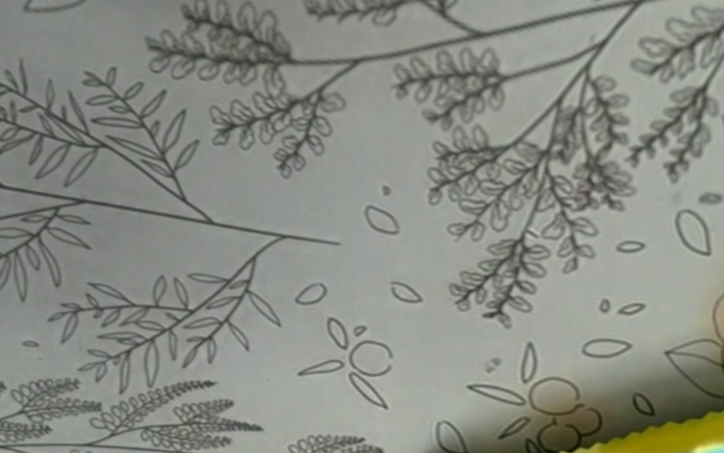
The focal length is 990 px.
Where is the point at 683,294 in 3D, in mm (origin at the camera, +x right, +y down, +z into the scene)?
(61, 13, 186)

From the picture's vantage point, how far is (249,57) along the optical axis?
6.90 inches

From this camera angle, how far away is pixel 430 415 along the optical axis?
0.654 ft

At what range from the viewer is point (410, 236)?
0.185 m

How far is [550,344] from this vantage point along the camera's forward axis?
191 millimetres

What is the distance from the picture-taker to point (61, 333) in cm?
19.9

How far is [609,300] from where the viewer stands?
7.37 inches

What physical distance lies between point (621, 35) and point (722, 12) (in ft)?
0.055

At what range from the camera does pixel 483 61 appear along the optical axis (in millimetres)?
173

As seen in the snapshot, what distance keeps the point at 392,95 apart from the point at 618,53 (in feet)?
0.130

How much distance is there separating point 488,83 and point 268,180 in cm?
4.4

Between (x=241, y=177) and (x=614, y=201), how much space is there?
0.068m

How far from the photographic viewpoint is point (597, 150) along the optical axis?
0.580ft

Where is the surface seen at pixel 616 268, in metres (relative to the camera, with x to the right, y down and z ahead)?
(0.048, 0.008, 0.185)

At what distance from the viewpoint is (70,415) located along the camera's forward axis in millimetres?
206

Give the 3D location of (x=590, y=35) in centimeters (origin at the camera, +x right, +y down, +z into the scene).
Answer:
(3.9, -3.2, 17.0)

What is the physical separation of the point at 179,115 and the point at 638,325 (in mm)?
95
